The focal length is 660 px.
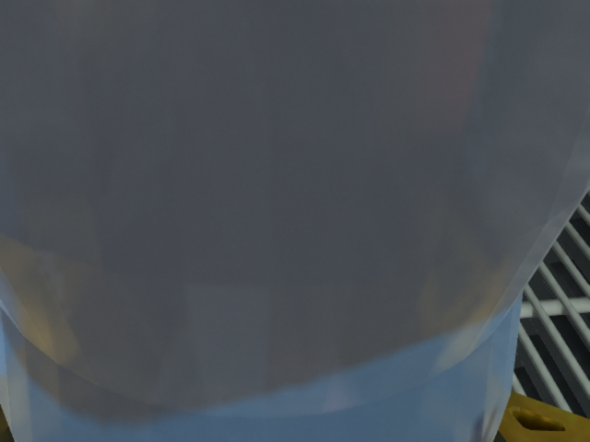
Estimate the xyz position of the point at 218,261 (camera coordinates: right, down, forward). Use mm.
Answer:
(-4, 2, 33)

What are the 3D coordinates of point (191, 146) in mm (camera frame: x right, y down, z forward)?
(-5, -3, 29)

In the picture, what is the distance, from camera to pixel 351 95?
0.090 ft

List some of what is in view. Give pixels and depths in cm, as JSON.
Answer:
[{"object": "wire shelf", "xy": [577, 304], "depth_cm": 21.2}]

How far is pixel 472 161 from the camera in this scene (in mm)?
32

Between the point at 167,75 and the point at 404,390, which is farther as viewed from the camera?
the point at 404,390

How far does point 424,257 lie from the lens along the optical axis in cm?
3.5

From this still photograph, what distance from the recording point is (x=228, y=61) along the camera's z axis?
0.026 m

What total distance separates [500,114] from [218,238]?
1.4 cm

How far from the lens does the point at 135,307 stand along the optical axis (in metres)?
0.037

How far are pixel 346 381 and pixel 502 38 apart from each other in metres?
0.024

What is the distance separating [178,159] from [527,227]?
0.021m

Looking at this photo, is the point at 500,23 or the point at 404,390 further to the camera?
the point at 404,390

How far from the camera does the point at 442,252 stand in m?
0.035

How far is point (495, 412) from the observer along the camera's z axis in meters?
0.060

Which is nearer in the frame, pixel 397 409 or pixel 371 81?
pixel 371 81

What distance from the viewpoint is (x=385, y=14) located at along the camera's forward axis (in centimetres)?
2.5
